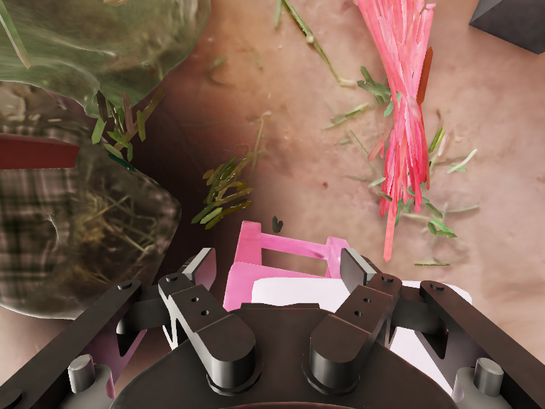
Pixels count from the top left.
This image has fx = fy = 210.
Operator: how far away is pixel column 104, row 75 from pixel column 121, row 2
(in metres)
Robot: ~0.150 m
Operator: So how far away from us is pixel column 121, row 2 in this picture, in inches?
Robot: Maybe 8.9 in.
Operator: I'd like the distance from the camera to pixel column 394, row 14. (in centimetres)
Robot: It's about 34.3 cm away.
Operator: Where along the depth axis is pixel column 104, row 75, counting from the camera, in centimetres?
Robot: 33.4 cm or so.
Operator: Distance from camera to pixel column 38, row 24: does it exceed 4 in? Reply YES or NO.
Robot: YES.
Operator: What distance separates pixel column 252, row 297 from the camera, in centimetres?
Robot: 23.4 cm or so.
